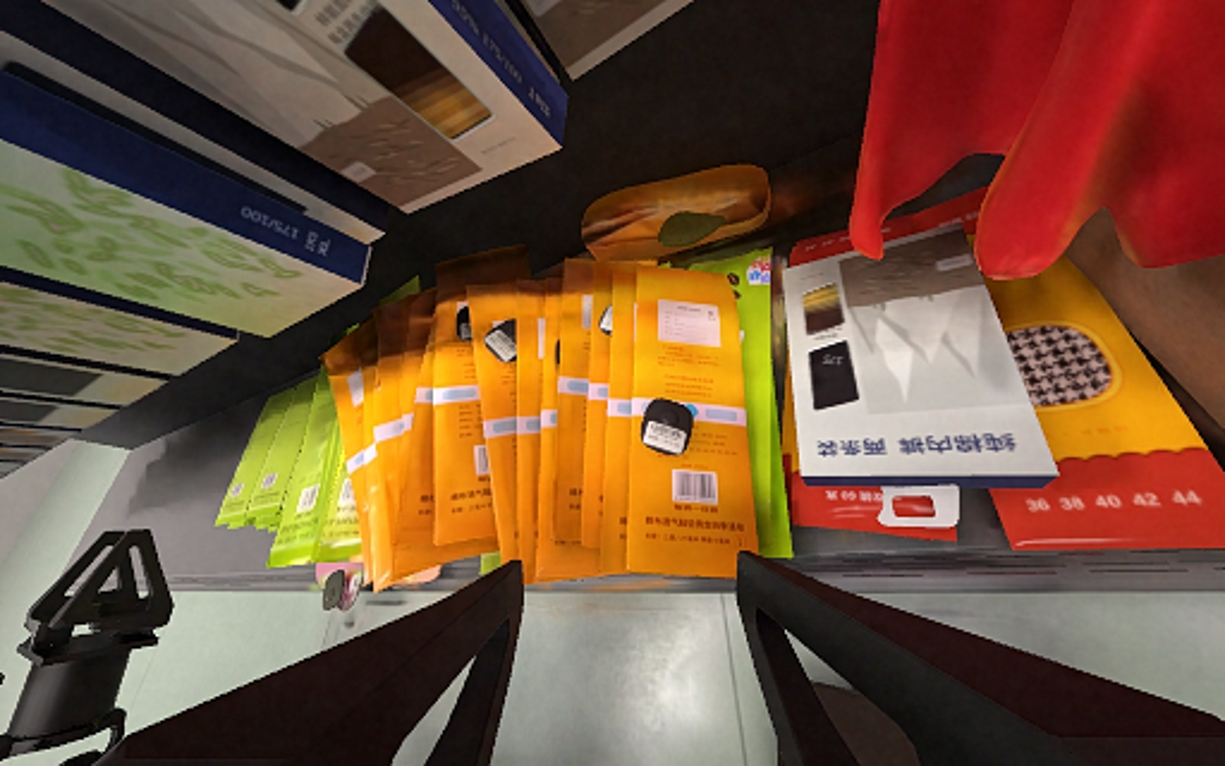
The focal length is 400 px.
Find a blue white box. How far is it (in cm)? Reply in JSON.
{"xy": [941, 398], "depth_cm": 26.9}
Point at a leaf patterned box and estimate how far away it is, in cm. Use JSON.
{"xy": [180, 211], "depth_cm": 20.0}
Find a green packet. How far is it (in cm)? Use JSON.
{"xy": [754, 305], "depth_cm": 39.7}
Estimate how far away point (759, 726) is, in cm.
41.3
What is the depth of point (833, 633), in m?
0.063
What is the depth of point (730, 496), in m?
0.322
